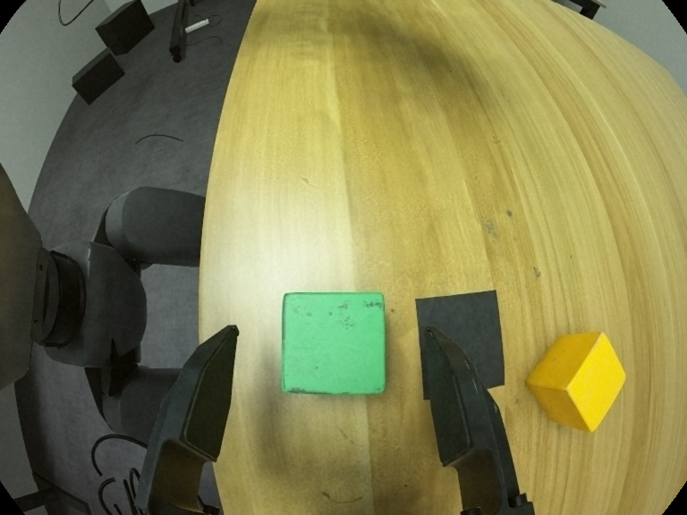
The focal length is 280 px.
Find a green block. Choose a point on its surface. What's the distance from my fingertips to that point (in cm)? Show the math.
Where the fingertips would meet: at (329, 331), depth: about 10.7 cm
Green block: at (327, 324), depth: about 10.5 cm
Ahead = object depth - fingertip depth = 10.5 - 10.7 = -0.2 cm
Right of the fingertips: about -0.1 cm
Down from the fingertips: about -0.4 cm
Straight-line distance = sqrt(ahead^2 + right^2 + down^2) = sqrt((-0.2)^2 + (-0.1)^2 + (-0.4)^2) = 0.5 cm
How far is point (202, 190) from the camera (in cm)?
106.0
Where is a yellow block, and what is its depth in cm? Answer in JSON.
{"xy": [582, 395], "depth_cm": 9.1}
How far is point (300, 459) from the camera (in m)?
0.124
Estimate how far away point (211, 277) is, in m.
0.152
